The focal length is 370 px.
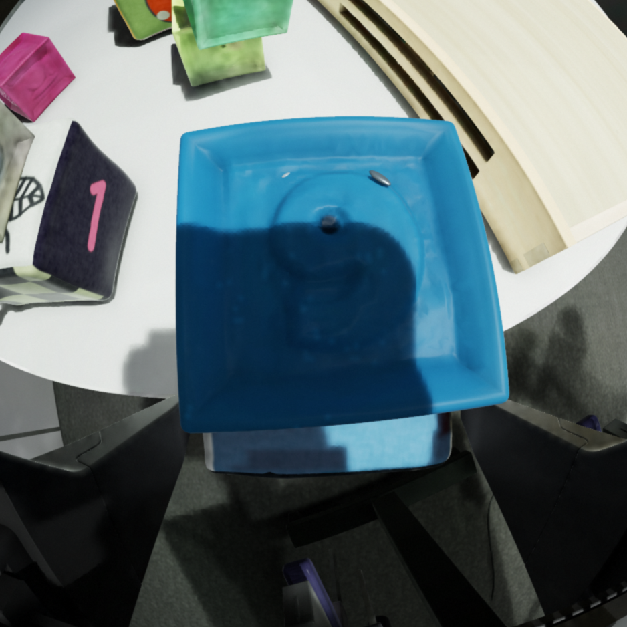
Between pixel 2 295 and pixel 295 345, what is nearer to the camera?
pixel 295 345

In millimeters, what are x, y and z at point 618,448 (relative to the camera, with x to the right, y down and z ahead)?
(56, 24, 48)

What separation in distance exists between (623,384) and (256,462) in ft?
4.508

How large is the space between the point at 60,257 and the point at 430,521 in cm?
101.9

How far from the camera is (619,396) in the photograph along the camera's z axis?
92.6 centimetres

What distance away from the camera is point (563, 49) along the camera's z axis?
183mm

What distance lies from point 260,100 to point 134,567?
10.02 inches

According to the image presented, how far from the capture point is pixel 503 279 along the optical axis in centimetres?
20.1

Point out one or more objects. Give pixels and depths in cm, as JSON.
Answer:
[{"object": "pink block", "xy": [11, 74], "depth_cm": 16.7}, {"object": "blue block", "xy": [354, 211], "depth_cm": 6.1}, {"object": "wooden tray", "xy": [527, 99], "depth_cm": 16.7}]

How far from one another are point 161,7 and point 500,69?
245 mm

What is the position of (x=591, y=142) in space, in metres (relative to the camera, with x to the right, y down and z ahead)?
(0.170, -0.108, 0.165)

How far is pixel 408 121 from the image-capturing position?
62 mm

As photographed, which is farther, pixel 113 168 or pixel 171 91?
pixel 171 91

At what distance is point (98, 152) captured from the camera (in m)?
0.151

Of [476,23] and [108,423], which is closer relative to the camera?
[476,23]

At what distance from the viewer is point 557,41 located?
7.24 inches

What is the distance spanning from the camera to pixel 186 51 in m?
0.188

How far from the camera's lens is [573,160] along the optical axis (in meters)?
0.161
